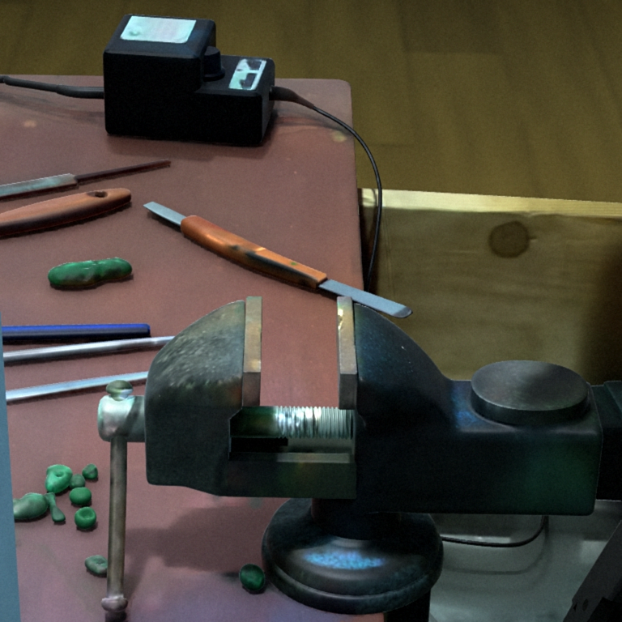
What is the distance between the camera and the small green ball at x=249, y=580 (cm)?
That's 75.8 cm.
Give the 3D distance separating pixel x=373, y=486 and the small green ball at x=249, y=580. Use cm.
Just about 6.7 cm.
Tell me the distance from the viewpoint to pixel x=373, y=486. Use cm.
That's 73.9 cm.
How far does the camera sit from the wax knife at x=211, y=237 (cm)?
101.2 cm.
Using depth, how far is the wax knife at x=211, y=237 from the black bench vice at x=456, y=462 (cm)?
It's about 31.5 cm.
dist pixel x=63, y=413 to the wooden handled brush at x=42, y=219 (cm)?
Looks like 18.6 cm.
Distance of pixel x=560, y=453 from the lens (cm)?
About 73.2 cm.
